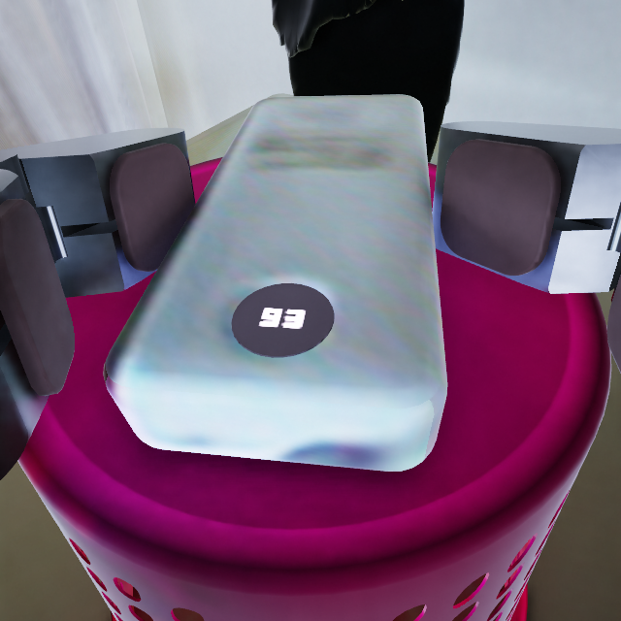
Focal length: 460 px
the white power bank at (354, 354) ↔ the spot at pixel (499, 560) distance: 0.066 m
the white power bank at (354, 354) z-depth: 0.087 m
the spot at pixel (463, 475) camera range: 0.107 m
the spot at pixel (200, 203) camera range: 0.131 m
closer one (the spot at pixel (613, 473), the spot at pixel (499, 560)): the spot at pixel (499, 560)
